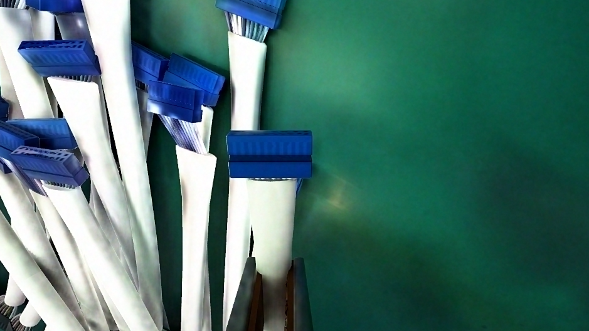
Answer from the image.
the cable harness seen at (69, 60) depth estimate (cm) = 14
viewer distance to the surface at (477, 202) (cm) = 15
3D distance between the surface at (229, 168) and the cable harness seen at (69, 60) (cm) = 10
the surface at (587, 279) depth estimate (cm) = 15
